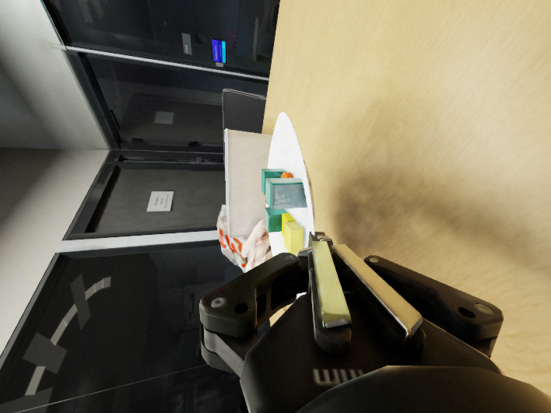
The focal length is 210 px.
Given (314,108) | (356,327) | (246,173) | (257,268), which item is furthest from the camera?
(246,173)

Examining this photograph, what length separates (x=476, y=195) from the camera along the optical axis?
152 millimetres

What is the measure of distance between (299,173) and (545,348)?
22.2 cm

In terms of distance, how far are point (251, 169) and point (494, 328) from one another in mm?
669

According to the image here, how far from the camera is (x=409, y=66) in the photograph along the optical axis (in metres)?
0.200

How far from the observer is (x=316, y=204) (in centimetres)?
42.2

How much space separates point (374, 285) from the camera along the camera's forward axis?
8.5 centimetres

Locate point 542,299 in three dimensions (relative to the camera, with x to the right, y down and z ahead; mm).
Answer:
(166, 58, 123)

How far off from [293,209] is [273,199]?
0.237ft

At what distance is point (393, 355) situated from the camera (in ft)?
0.218

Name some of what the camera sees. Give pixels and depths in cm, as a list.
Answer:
- green block (274, 218): 28.2 cm
- white plate (289, 152): 26.9 cm

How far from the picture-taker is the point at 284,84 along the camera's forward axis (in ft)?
1.939

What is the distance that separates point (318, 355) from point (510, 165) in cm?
17.8

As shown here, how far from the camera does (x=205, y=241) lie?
2.011 metres

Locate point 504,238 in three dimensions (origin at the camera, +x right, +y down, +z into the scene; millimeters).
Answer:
(161, 22, 138)

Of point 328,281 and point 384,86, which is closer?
point 328,281

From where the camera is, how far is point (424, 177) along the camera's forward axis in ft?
0.630

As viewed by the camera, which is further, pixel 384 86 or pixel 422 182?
pixel 384 86
